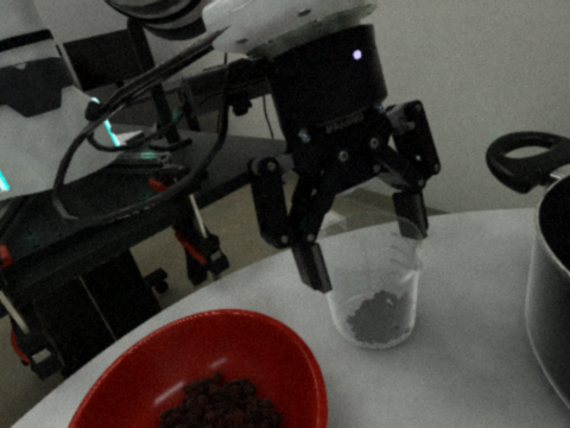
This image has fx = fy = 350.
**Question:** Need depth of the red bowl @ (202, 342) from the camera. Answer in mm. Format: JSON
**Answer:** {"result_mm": 279}

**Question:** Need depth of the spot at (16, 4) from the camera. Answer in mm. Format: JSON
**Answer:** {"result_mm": 358}

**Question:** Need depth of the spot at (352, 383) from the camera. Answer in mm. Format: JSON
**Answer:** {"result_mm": 269}

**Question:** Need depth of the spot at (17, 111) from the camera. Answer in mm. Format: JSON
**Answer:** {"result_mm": 376}

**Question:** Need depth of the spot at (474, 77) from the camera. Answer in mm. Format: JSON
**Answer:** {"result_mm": 1243}

